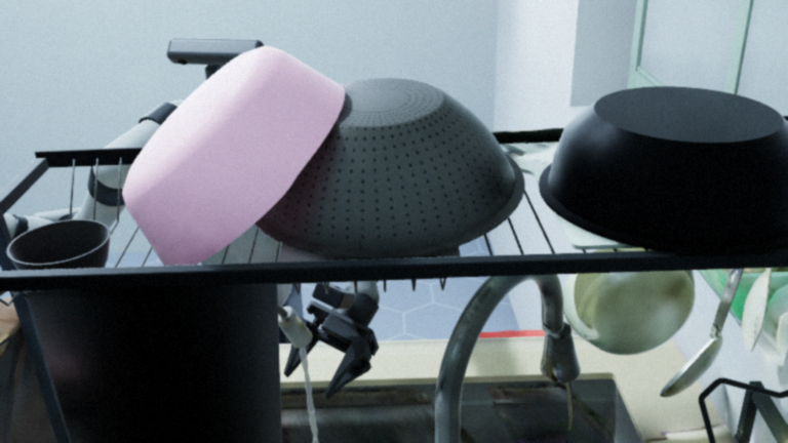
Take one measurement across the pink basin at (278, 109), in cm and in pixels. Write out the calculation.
True size ≈ 20.3 cm
Edges: (145, 236), (313, 68)
Size in the image = √((313 − 145)² + (236 − 68)²) = 238 px
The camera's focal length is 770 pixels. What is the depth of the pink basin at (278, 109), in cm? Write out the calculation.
Distance from the camera = focal length × true size ÷ size in the image = 770 × 20.3 ÷ 238 = 65.7 cm
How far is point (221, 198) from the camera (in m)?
0.609
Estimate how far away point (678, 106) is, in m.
0.682
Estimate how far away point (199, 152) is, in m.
0.605
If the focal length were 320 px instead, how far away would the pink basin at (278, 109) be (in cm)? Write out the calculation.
Distance from the camera = focal length × true size ÷ size in the image = 320 × 20.3 ÷ 238 = 27.3 cm
